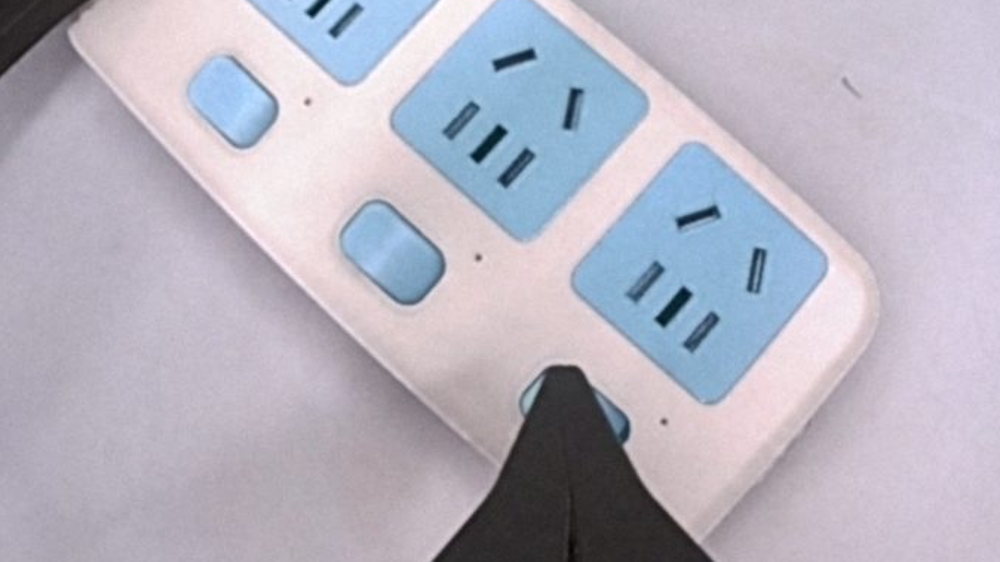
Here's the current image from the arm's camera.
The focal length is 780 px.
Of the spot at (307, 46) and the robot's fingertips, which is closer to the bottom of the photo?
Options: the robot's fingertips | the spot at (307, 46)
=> the robot's fingertips
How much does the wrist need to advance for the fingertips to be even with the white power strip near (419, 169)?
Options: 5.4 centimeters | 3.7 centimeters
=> 3.7 centimeters
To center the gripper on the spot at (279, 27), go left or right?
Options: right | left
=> left
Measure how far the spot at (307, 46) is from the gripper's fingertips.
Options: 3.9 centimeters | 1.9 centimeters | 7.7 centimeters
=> 7.7 centimeters
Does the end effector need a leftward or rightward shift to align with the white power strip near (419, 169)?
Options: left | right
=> left
